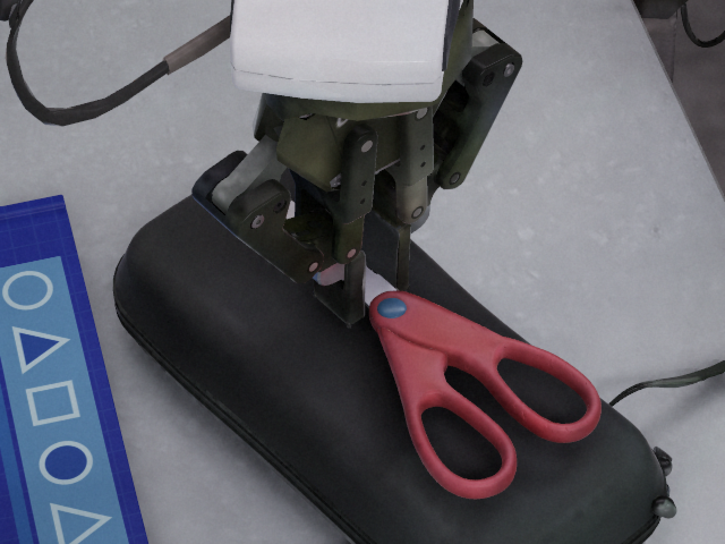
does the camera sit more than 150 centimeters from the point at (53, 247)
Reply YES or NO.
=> NO
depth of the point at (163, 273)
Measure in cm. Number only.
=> 90
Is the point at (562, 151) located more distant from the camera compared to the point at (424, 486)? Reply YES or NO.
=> YES
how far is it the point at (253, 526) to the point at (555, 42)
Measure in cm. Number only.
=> 30
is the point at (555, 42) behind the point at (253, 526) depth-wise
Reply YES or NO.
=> YES
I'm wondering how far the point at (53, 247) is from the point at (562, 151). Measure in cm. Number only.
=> 23
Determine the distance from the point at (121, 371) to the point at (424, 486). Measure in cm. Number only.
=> 16
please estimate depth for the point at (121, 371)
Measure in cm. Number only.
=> 94
